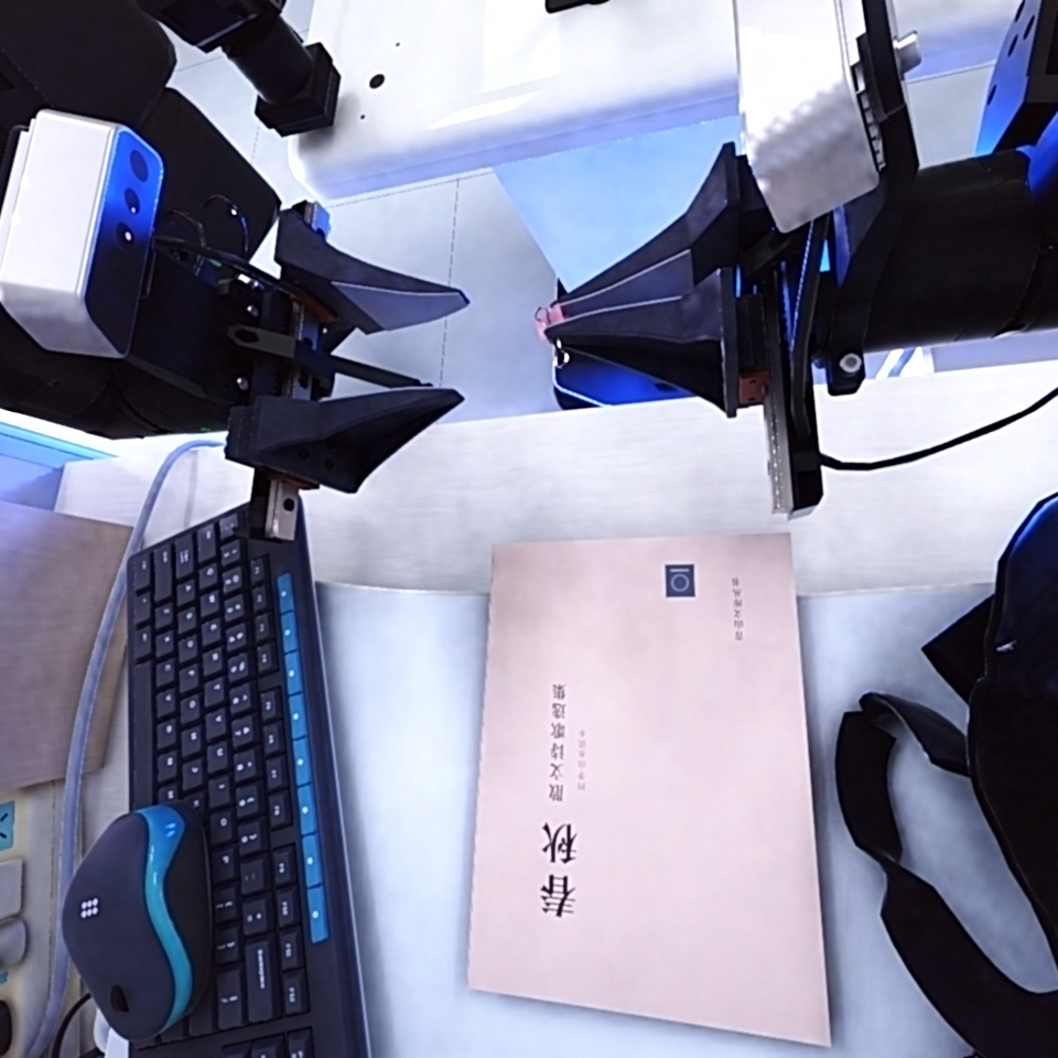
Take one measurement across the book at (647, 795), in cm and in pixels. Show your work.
Physical size ≈ 16.4 cm
Edges: (477, 802), (811, 789)
Size in the image = √((811 − 477)² + (802 − 789)²) = 334 px
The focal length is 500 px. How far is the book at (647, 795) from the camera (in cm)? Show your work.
Depth = focal length × physical size / size in the image = 500 × 16.4 / 334 = 24.6 cm
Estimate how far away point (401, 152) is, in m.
0.49
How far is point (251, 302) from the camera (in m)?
0.23
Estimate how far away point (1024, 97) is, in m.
0.15
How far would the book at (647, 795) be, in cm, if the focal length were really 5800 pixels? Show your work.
Depth = focal length × physical size / size in the image = 5800 × 16.4 / 334 = 284.8 cm
